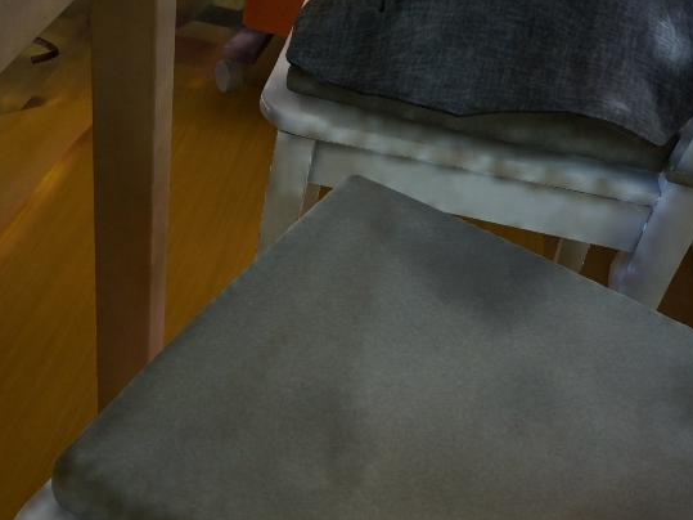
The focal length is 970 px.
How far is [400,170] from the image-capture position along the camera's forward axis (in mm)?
922

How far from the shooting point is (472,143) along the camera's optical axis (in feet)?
2.999

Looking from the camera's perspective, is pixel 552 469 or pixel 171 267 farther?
pixel 171 267

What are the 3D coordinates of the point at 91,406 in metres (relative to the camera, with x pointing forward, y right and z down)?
(1.199, -0.315, 0.181)

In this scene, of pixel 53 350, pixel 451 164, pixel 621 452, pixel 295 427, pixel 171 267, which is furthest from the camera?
pixel 171 267

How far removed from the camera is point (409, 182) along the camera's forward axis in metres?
0.929

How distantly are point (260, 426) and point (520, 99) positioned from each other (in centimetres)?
42.8

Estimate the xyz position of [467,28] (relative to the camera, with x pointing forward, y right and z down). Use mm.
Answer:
(857, 106, -203)

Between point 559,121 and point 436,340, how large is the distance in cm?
37.7

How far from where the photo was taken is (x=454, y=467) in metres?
0.529

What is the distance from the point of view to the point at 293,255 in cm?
65.5

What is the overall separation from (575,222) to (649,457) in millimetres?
407

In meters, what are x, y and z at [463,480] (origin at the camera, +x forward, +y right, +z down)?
(0.523, 0.063, 0.119)

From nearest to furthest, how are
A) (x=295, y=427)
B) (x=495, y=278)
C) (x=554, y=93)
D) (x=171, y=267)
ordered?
(x=295, y=427)
(x=495, y=278)
(x=554, y=93)
(x=171, y=267)

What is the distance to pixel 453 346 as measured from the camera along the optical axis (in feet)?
1.994

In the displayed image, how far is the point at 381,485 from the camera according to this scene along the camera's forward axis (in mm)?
509

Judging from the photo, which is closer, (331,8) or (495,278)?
(495,278)

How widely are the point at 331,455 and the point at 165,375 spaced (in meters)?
0.104

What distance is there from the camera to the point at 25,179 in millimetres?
1574

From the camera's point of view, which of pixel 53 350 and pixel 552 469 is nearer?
pixel 552 469

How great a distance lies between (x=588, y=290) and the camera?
68.7cm

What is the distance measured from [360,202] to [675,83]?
1.119ft

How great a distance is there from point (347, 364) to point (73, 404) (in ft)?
2.349
